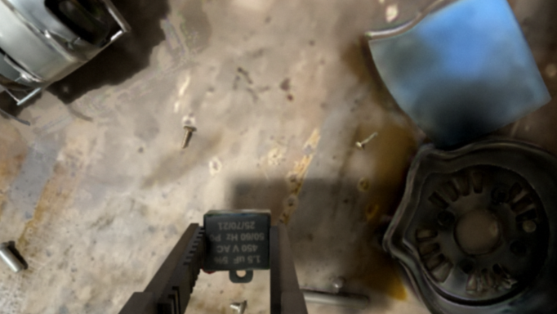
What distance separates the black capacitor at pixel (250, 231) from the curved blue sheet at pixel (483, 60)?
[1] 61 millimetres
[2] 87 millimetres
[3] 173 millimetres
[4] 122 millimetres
[3]
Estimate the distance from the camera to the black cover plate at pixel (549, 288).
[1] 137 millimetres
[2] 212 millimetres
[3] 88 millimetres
[2]
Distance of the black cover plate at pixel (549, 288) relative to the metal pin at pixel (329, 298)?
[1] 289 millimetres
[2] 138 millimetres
[2]
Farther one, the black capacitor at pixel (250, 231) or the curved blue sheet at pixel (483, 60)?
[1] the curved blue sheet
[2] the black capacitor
[1]
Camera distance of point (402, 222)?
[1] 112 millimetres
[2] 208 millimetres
[2]
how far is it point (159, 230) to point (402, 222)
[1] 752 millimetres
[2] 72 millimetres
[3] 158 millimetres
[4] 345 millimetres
[3]
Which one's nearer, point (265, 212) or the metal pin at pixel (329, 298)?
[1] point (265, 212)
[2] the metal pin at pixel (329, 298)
[1]
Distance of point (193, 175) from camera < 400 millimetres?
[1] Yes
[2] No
[1]
